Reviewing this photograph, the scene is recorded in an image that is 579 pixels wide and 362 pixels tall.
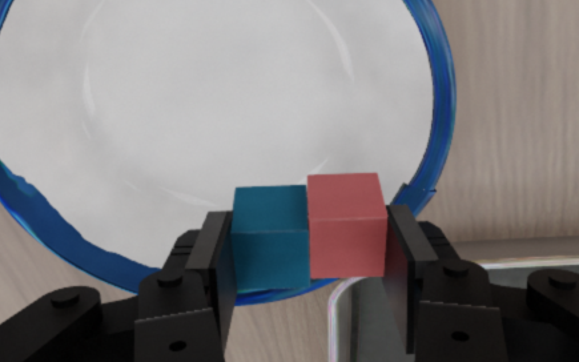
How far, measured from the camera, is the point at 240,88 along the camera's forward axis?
194 millimetres

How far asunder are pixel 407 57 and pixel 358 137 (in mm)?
41

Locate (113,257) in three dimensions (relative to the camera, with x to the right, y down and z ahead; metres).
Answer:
(-0.061, 0.027, 0.200)

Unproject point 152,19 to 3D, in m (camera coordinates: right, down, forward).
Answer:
(-0.044, -0.051, 0.178)

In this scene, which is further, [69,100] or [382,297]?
[382,297]

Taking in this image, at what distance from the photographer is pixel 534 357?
4.10 inches

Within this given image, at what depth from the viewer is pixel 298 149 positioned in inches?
8.15

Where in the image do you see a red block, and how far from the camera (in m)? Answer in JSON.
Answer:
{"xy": [342, 210], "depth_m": 0.144}

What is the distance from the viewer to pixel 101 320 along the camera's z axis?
107 mm

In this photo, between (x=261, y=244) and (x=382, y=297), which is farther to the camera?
(x=382, y=297)

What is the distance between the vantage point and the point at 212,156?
8.20 inches

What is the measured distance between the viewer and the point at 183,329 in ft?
0.28

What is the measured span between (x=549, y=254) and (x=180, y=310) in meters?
0.18

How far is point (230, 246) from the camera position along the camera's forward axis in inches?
5.66

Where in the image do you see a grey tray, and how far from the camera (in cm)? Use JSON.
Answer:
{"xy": [577, 244], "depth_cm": 23.7}

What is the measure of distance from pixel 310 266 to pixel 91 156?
9.4 cm

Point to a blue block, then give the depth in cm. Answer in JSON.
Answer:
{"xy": [260, 249], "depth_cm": 14.7}

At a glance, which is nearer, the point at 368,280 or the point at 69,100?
the point at 69,100

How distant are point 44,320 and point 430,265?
72mm

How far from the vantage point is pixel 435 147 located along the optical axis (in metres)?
0.17
